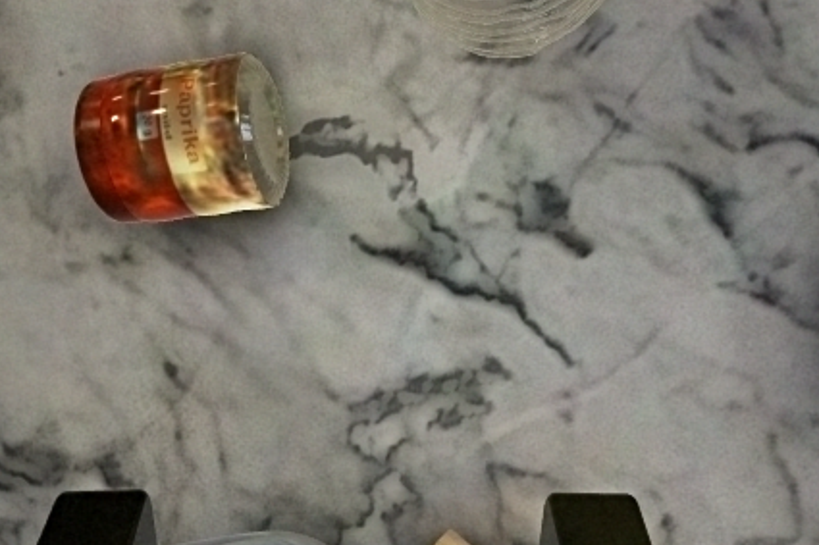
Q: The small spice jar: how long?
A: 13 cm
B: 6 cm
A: B: 6 cm
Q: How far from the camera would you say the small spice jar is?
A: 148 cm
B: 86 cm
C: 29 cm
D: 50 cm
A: C: 29 cm
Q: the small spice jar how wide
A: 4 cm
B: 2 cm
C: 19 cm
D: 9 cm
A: A: 4 cm
